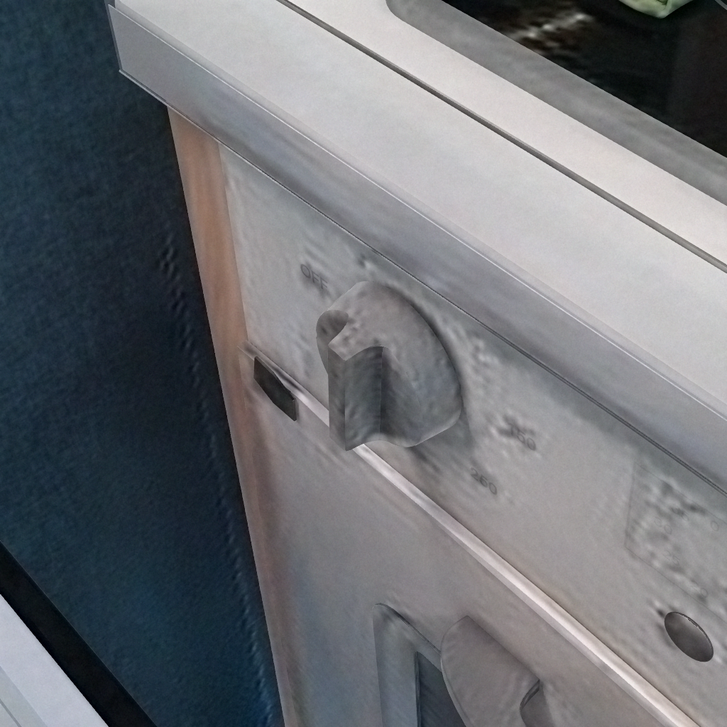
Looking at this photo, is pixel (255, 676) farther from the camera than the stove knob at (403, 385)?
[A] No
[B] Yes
B

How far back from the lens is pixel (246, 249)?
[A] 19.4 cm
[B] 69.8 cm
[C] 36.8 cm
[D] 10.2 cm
C

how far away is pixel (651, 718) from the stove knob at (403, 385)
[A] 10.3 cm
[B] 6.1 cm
A

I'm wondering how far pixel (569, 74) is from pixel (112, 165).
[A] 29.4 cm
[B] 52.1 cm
A

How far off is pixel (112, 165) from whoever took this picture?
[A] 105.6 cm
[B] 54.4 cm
B

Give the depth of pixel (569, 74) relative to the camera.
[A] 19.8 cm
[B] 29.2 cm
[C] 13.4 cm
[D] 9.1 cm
B

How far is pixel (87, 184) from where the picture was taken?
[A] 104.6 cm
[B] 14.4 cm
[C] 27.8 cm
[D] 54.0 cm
D

